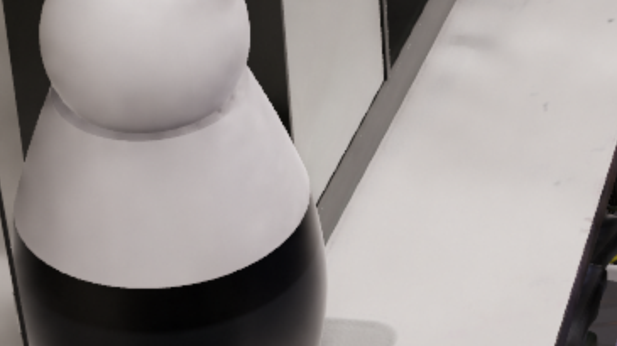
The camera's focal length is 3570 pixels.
Query: please estimate depth for pixel (x=406, y=78)
A. 3.83 m
B. 0.94 m
C. 1.89 m
Result: A
Query: What's the z-distance of pixel (x=193, y=151) from the camera?
A. 3.19 m
B. 15.14 m
C. 6.95 m
Result: A
Query: 1.5 m — is pixel (x=374, y=14) closer than that to the camera?
A. Yes
B. No
Result: B
Query: how far away is pixel (x=315, y=186) from the camera in this shot
A. 1.69 m
B. 3.54 m
Result: B
Query: Guess how far pixel (x=315, y=76) is from the lens.
A. 3.49 m
B. 5.50 m
C. 2.21 m
Result: A
Query: So how far away from us is pixel (x=374, y=279) in this picture?
A. 1.95 m
B. 3.58 m
Result: B
Query: Depth to pixel (x=507, y=110), please.
A. 6.09 m
B. 3.80 m
Result: B
Query: Quick check: how far is pixel (x=374, y=14) from pixel (x=507, y=110)?
A. 0.35 m
B. 0.23 m
Result: B
